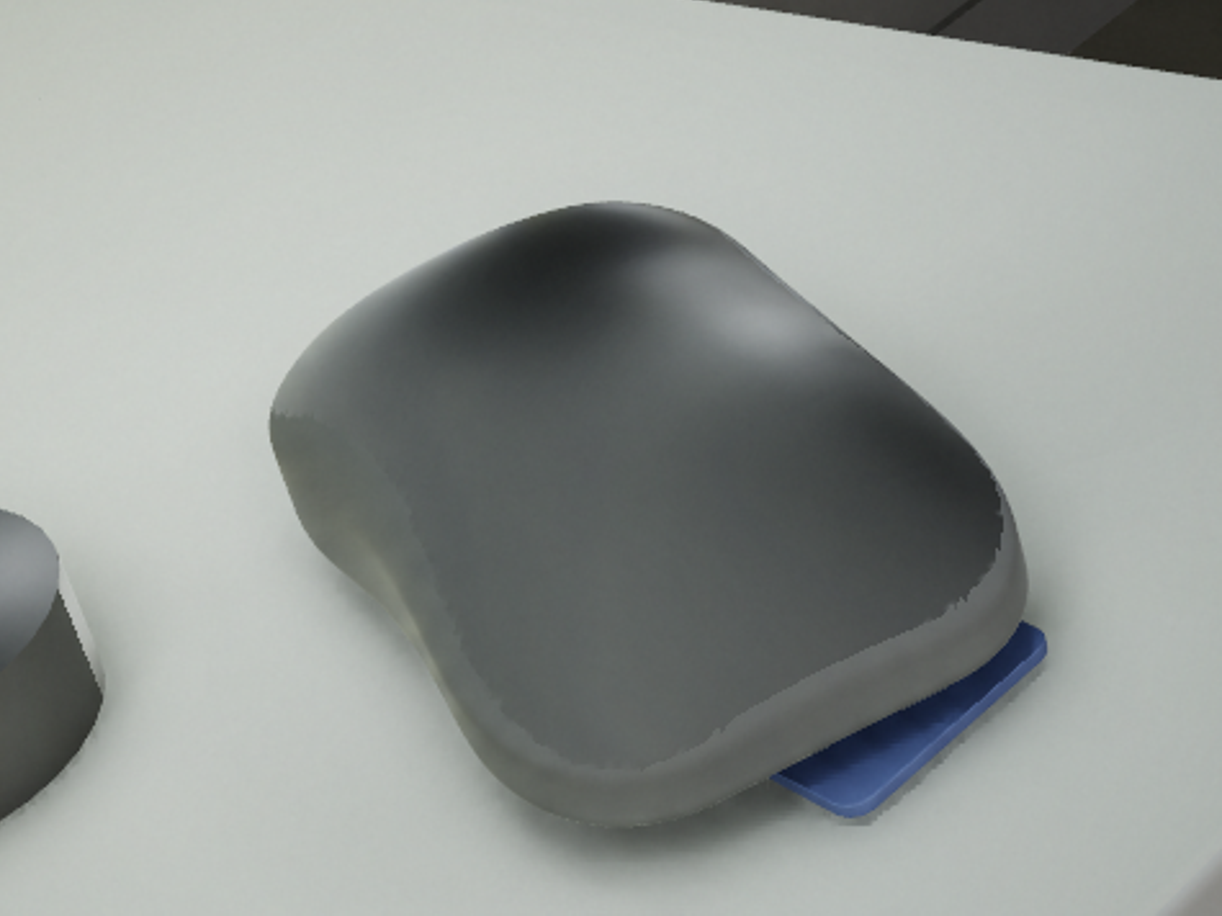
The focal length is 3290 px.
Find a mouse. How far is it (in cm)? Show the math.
Pixel: (778, 572)
Endpoints: (428, 668), (854, 342)
Span in the image = √((854 - 428)² + (668 - 342)²) = 536 px
Actual span ≈ 6.4 cm
Depth = focal length × actual span / span in the image = 3290 × 6.4 / 536 = 39.3 cm
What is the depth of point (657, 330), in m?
0.386
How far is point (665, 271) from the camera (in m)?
0.395
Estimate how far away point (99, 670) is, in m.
0.423
